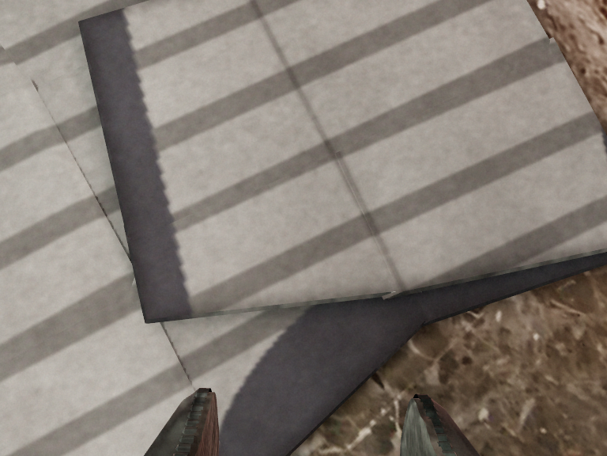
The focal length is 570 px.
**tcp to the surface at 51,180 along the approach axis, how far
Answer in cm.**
8.2

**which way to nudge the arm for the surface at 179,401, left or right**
left

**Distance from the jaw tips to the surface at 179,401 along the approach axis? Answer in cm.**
4.1

